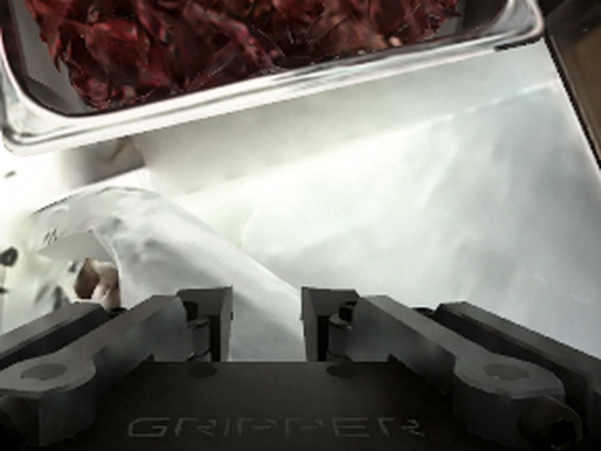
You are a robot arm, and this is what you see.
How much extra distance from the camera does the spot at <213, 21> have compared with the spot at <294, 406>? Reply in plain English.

The spot at <213, 21> sits 23.9 cm further back.

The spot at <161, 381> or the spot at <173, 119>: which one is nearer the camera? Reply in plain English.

Pretty sure it's the spot at <161, 381>.

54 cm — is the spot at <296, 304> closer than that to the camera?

Yes

